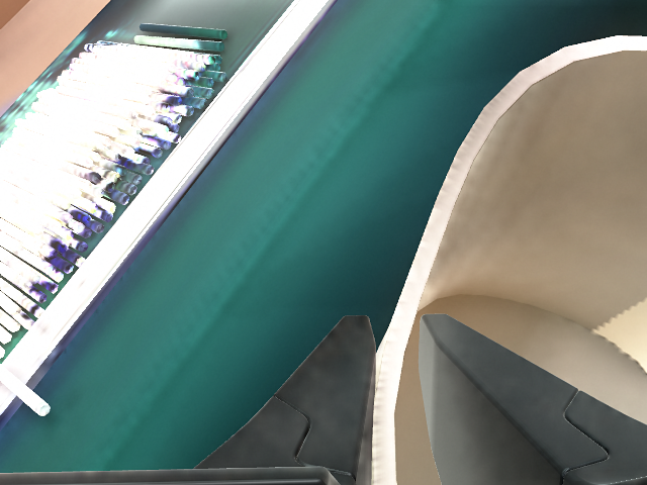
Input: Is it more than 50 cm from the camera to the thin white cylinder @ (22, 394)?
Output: nope
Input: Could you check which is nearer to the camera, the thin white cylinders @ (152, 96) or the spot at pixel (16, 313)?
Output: the spot at pixel (16, 313)
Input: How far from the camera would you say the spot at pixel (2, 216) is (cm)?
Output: 55.3 cm
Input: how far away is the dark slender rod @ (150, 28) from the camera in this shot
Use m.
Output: 0.657 m
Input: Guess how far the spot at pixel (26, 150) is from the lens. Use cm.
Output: 58.9 cm
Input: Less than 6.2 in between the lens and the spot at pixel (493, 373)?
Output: yep
